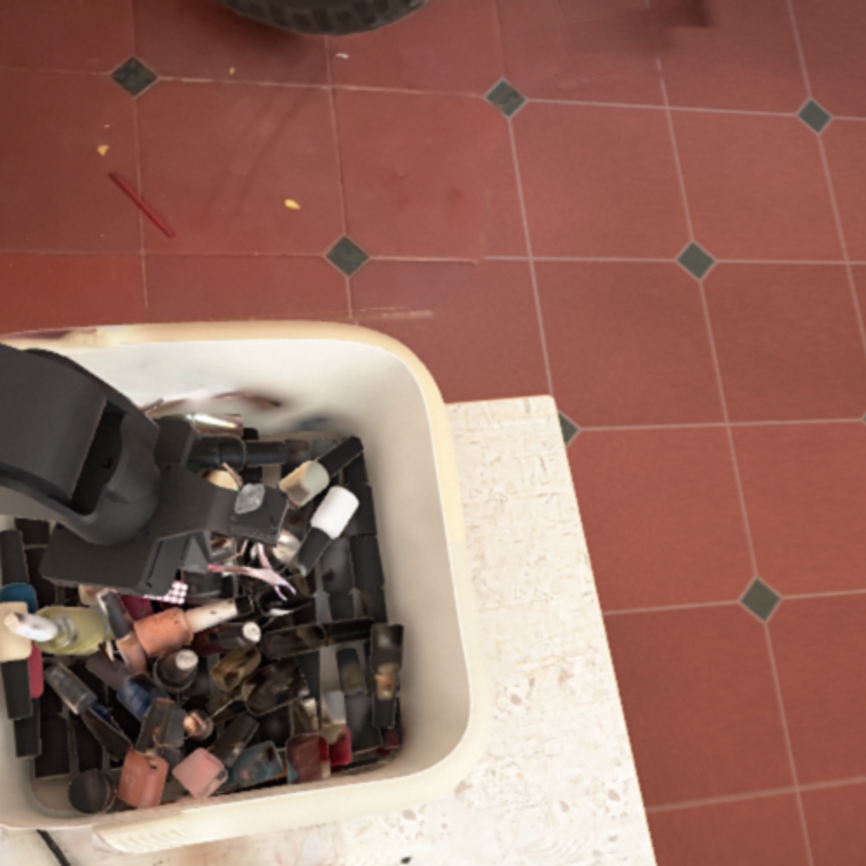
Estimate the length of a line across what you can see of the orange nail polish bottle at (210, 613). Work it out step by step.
True size ≈ 8.0 cm
Edge pixels: (139, 641), (250, 598)
Apparent size = √((250 − 139)² + (641 − 598)²) = 119 px
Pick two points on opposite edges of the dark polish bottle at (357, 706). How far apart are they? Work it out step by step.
True size ≈ 7.7 cm
Edge pixels: (344, 648), (367, 751)
Apparent size = √((367 − 344)² + (751 − 648)²) = 106 px
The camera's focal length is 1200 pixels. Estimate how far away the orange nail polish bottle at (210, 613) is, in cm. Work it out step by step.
Distance from the camera = focal length × true size / apparent size = 1200 × 8.0 / 119 = 80.7 cm
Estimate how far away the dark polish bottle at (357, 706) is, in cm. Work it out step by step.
Distance from the camera = focal length × true size / apparent size = 1200 × 7.7 / 106 = 87.2 cm
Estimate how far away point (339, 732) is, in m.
0.864
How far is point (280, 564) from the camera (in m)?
0.867
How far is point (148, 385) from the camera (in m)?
0.836
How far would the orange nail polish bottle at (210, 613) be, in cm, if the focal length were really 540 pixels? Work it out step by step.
Distance from the camera = focal length × true size / apparent size = 540 × 8.0 / 119 = 36.3 cm
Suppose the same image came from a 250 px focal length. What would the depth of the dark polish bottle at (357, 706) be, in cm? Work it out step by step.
Distance from the camera = focal length × true size / apparent size = 250 × 7.7 / 106 = 18.2 cm
